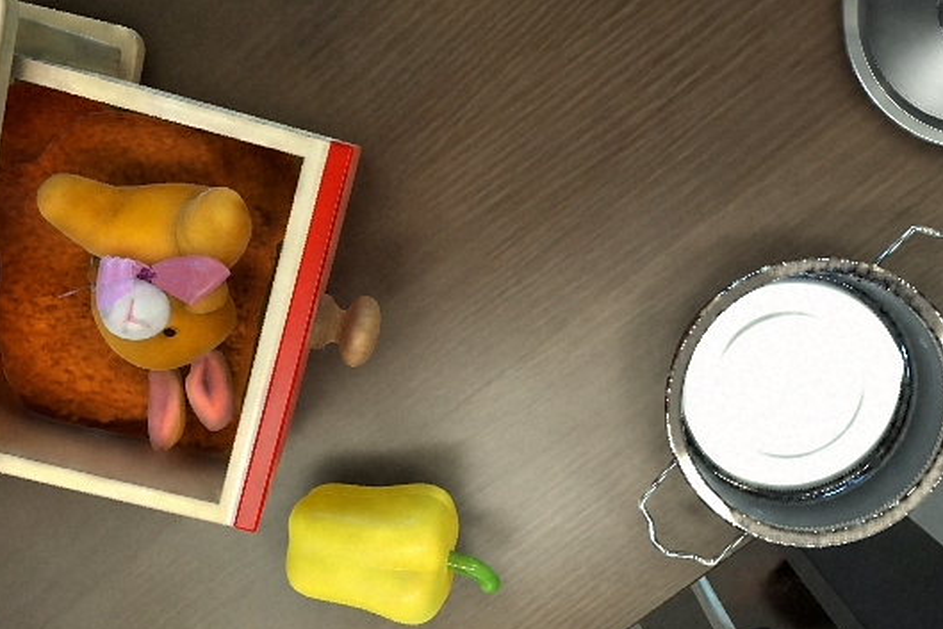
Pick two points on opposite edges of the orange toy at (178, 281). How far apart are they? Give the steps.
Real size ≈ 4.7 cm
Edges: (96, 321), (245, 250)
Apparent size = √((245 - 96)² + (321 - 250)²) = 165 px
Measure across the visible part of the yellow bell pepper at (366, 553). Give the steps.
Real size ≈ 6.1 cm
Edges: (287, 553), (461, 553)
Apparent size = 461 - 287 = 174 px
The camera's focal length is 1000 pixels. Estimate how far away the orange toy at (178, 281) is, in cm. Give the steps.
Distance = focal length × real size / apparent size = 1000 × 4.7 / 165 = 28.5 cm
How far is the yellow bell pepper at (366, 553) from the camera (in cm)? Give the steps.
Distance = focal length × real size / apparent size = 1000 × 6.1 / 174 = 35.1 cm
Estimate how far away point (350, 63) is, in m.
0.356
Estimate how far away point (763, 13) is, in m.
0.347
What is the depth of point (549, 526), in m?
0.377
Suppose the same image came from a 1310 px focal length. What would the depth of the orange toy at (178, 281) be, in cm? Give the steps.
Distance = focal length × real size / apparent size = 1310 × 4.7 / 165 = 37.3 cm
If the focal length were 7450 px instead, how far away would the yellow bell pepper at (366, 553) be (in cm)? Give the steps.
Distance = focal length × real size / apparent size = 7450 × 6.1 / 174 = 261.2 cm
